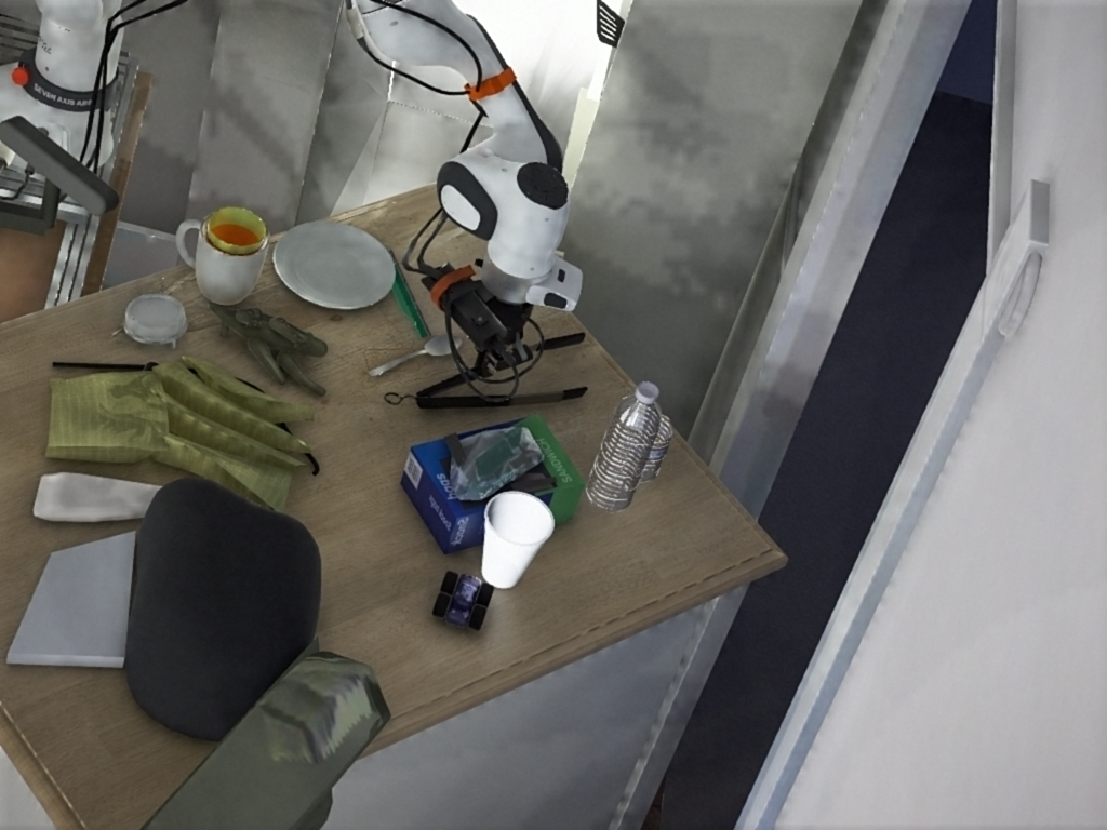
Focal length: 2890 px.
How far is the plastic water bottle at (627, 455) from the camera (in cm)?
373.3
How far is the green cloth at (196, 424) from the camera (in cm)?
366.1
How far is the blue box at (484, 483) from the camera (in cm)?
371.8
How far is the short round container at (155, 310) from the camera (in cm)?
377.6
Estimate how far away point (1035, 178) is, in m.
2.663
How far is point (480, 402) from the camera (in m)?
3.837
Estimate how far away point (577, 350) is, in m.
3.978
